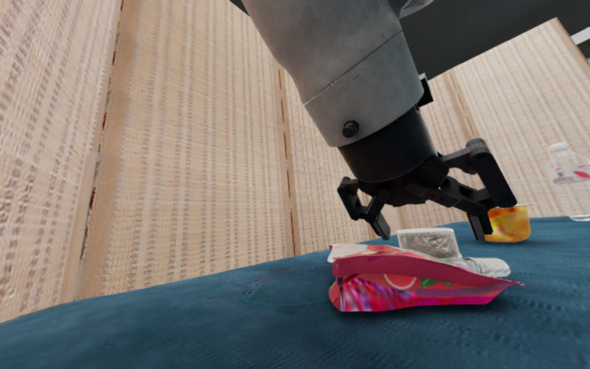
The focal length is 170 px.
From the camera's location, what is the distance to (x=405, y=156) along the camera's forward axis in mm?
139

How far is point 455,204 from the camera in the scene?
0.162 metres

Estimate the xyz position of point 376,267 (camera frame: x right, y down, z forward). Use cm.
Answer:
(5.5, 5.6, 11.8)

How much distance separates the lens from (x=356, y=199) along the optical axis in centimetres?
24.2

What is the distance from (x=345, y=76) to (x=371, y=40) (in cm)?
2.4

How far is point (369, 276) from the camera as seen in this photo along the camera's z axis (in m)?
0.118

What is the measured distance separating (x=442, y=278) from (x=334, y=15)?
177 mm

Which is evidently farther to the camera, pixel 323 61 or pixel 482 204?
pixel 482 204

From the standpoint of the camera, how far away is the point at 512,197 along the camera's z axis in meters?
0.139

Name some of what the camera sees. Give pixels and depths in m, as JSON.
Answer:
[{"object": "red jelly drink pouch", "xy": [376, 273], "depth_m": 0.119}]

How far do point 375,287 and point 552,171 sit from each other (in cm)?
83.0

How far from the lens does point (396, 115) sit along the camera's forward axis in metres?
0.122

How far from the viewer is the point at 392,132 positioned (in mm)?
132

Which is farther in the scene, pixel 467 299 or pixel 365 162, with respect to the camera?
pixel 365 162

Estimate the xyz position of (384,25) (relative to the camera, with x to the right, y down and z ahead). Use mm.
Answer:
(56, -99, 108)

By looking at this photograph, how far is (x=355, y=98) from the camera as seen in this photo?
4.73 inches

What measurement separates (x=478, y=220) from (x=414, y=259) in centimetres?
11.6

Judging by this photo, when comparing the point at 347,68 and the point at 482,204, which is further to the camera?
the point at 482,204
